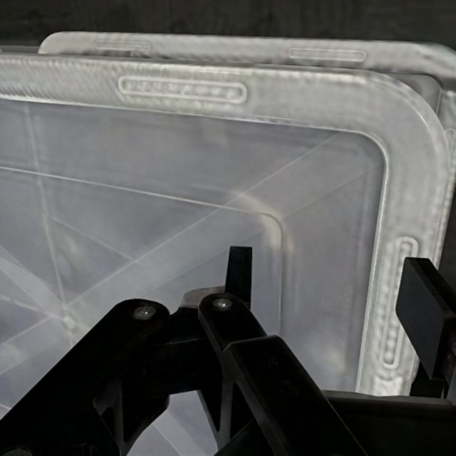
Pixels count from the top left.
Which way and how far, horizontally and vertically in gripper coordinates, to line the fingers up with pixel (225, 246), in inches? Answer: 1.6in left, then 2.1in down
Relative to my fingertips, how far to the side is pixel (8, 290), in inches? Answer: 9.7in left
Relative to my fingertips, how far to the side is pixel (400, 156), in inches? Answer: 2.0in right
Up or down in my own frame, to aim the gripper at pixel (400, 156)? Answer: up
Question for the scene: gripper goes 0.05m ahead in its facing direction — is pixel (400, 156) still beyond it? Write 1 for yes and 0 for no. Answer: 1
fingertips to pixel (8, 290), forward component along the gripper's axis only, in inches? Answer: 9.8in
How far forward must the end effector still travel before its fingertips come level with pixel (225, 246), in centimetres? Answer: 15.0cm
